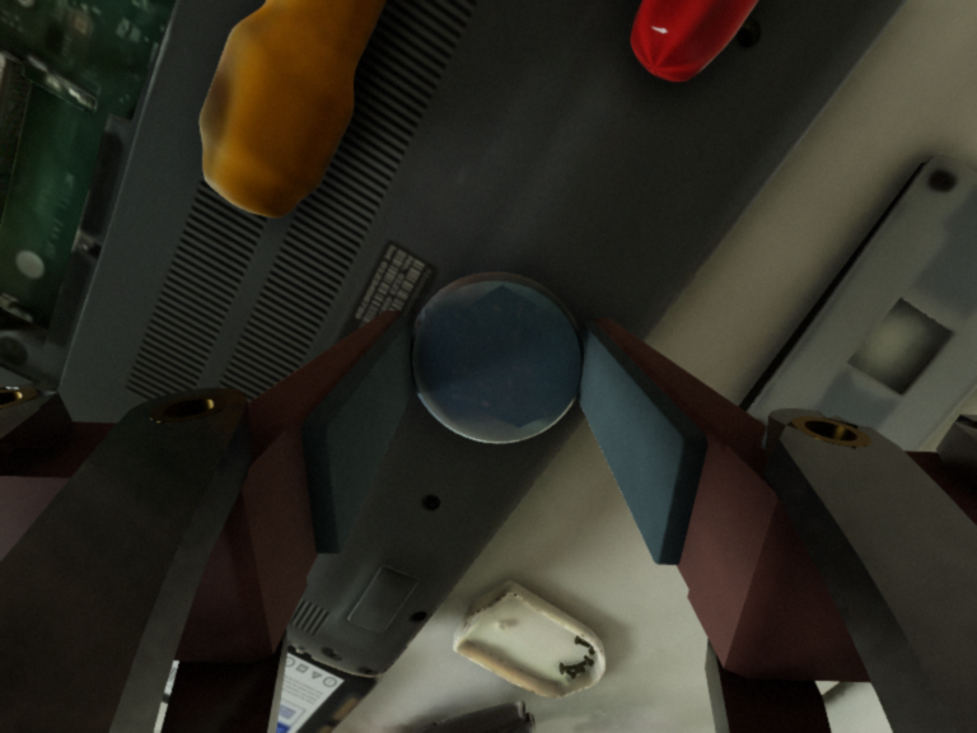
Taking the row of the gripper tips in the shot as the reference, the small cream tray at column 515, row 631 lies below it.
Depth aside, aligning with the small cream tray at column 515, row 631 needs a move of 1.0 centimeters right and 14.6 centimeters down.
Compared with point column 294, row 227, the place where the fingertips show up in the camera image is lower.
